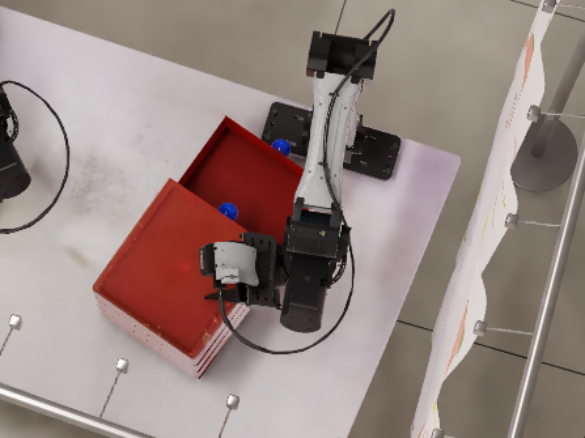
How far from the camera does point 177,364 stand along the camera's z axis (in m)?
4.54

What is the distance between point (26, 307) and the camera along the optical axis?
15.089 feet

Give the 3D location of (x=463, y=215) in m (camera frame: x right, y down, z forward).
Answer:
(0.293, -0.007, 5.395)

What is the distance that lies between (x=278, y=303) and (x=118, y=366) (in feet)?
1.56

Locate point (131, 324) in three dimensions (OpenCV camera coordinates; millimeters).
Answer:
(-227, 149, 4468)

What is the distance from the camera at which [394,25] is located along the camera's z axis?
546.0 cm

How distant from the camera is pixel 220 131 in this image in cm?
455.8

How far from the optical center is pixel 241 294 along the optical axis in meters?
4.31

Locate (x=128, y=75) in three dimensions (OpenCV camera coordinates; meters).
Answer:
(-0.241, -0.213, 4.671)

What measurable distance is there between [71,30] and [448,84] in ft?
3.17

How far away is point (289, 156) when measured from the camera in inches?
183.14

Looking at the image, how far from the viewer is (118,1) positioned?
5.46 metres

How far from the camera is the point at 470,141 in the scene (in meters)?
5.42

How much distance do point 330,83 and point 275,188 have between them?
39.4 cm

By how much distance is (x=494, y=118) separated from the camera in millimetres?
5430
